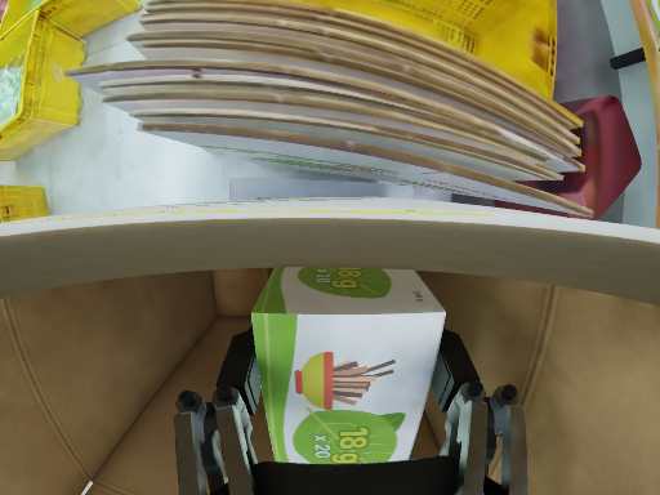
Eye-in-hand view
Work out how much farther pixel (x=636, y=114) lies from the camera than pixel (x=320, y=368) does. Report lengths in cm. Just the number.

53.9

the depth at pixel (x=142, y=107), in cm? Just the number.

26.5

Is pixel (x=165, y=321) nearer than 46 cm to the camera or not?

yes

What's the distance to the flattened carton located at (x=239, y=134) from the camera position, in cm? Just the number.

24.1

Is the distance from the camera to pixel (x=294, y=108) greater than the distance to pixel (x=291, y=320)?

yes

